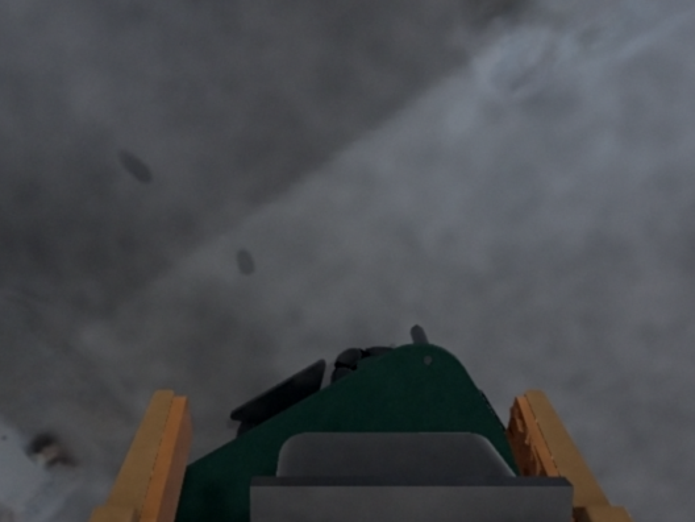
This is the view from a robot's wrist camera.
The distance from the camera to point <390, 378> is eighty-one centimetres.
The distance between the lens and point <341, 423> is eighty-two centimetres.
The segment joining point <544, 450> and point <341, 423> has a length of seventy-two centimetres.
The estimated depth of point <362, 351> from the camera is one hundred two centimetres.
